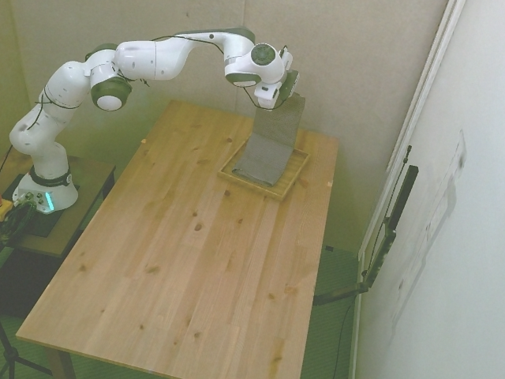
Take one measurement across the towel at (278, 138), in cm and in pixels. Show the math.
Actual span: about 17.4 cm
Edges: (252, 128), (294, 145)
Span in pixels = sqrt((294 - 252)^2 + (145 - 128)^2) = 45 px
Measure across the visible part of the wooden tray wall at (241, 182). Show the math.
Actual span: about 25.2 cm
Edges: (219, 174), (282, 199)
Span in pixels = sqrt((282 - 219)^2 + (199 - 174)^2) = 68 px
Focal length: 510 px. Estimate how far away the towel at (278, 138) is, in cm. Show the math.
Distance from the camera = focal length * actual span / span in pixels = 510 * 17.4 / 45 = 197.2 cm
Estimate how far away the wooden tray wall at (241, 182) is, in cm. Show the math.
Distance from the camera = focal length * actual span / span in pixels = 510 * 25.2 / 68 = 189.0 cm
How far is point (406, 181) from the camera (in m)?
1.30
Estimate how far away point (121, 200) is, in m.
1.70
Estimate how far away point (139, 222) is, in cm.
164.5
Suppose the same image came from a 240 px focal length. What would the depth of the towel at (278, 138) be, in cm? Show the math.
Distance from the camera = focal length * actual span / span in pixels = 240 * 17.4 / 45 = 92.8 cm
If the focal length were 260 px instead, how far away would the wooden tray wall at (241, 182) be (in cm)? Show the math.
Distance from the camera = focal length * actual span / span in pixels = 260 * 25.2 / 68 = 96.4 cm
